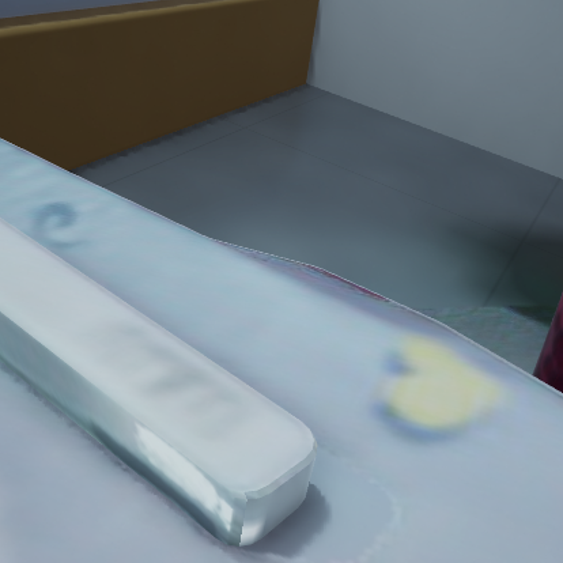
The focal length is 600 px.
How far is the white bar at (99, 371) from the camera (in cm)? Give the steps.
Physical size ≈ 3.7 cm
Edge pixels: (65, 413), (145, 316)
Size in the image = √((145 - 65)² + (413 - 316)²) = 126 px
Distance from the camera = focal length × physical size / size in the image = 600 × 3.7 / 126 = 17.6 cm
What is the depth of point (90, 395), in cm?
16.8
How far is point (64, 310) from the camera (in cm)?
18.7
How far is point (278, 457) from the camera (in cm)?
15.9
